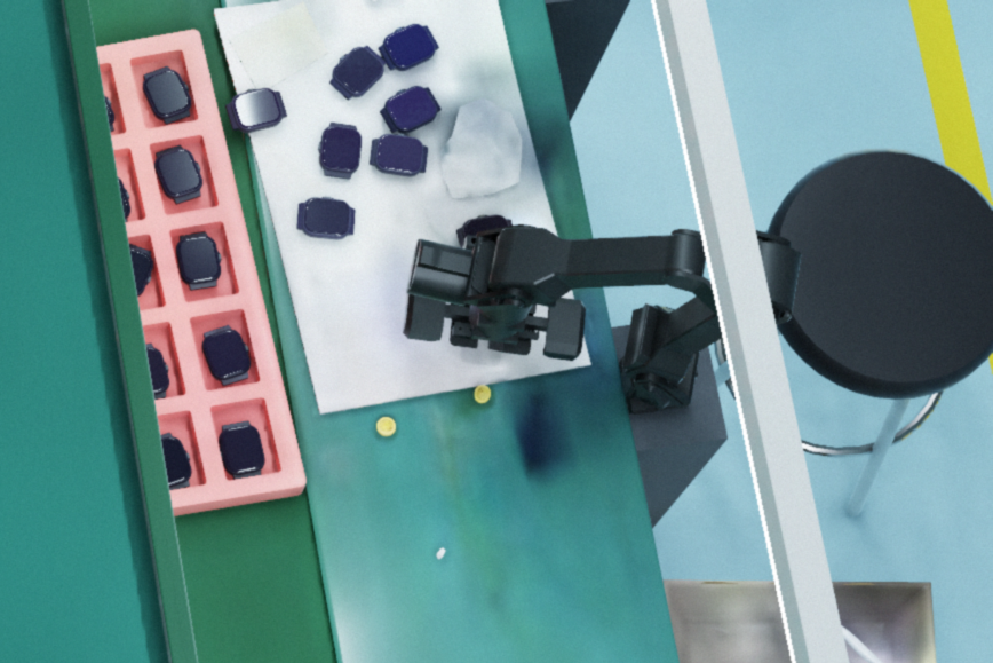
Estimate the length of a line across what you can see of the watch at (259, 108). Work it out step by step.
Real size ≈ 6.1 cm
Edge pixels: (228, 118), (282, 101)
Size in the image = √((282 − 228)² + (118 − 101)²) = 57 px
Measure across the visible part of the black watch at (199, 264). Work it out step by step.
Real size ≈ 6.1 cm
Edge pixels: (194, 233), (204, 288)
Size in the image = √((204 − 194)² + (288 − 233)²) = 56 px
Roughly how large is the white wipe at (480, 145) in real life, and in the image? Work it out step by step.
Real size ≈ 10.8 cm
Edge pixels: (476, 100), (485, 194)
Size in the image = √((485 − 476)² + (194 − 100)²) = 94 px
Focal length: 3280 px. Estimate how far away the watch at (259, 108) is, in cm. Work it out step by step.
Distance = focal length × real size ÷ size in the image = 3280 × 6.1 ÷ 57 = 351.0 cm
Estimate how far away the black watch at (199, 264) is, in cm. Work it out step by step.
Distance = focal length × real size ÷ size in the image = 3280 × 6.1 ÷ 56 = 357.3 cm
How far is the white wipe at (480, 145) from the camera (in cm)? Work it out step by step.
Distance = focal length × real size ÷ size in the image = 3280 × 10.8 ÷ 94 = 376.9 cm
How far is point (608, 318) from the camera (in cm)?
353.8
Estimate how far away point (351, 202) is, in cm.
353.0
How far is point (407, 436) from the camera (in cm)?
347.0
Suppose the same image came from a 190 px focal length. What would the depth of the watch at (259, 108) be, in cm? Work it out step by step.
Distance = focal length × real size ÷ size in the image = 190 × 6.1 ÷ 57 = 20.3 cm
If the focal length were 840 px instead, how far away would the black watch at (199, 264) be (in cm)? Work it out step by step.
Distance = focal length × real size ÷ size in the image = 840 × 6.1 ÷ 56 = 91.5 cm
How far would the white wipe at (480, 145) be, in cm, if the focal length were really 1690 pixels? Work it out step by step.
Distance = focal length × real size ÷ size in the image = 1690 × 10.8 ÷ 94 = 194.2 cm
